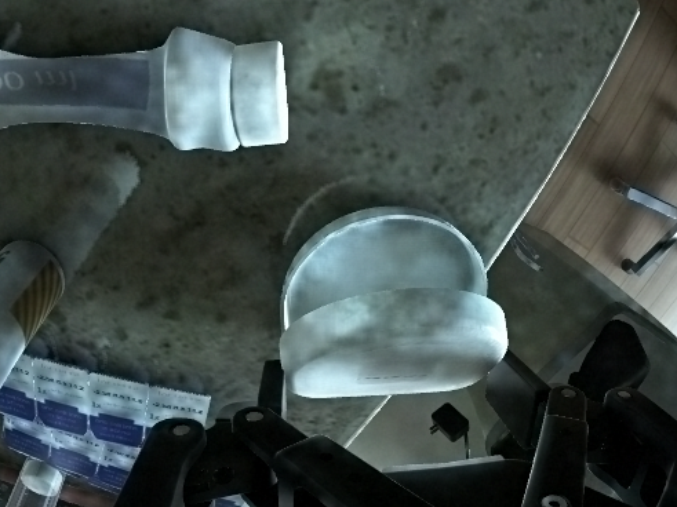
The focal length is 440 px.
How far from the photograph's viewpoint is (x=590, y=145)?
1.109m

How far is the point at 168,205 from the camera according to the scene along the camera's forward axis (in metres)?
0.150

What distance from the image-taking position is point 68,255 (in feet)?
0.506

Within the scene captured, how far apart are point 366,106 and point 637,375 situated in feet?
2.142

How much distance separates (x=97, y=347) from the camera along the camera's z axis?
0.586 feet

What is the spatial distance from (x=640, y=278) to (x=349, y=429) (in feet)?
5.264

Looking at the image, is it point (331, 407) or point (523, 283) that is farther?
point (523, 283)

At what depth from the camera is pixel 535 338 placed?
2.350ft

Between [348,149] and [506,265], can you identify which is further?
[506,265]

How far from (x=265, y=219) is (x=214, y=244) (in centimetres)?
2.2

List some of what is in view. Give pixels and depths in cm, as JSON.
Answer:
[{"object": "white container", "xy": [368, 338], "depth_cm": 11.8}, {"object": "small bottle", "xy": [4, 325], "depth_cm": 11.4}]

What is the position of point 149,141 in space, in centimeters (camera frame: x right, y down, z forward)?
(-6.3, -3.9, 13.8)

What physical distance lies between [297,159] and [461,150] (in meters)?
0.058

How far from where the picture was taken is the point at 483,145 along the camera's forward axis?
15.2 cm

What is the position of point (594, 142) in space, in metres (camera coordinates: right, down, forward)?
(0.739, -0.327, 1.105)

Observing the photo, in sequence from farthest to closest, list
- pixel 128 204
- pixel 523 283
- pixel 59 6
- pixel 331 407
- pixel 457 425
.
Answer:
pixel 523 283, pixel 457 425, pixel 331 407, pixel 128 204, pixel 59 6

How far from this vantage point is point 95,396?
6.97 inches

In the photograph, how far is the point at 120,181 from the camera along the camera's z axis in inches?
5.63
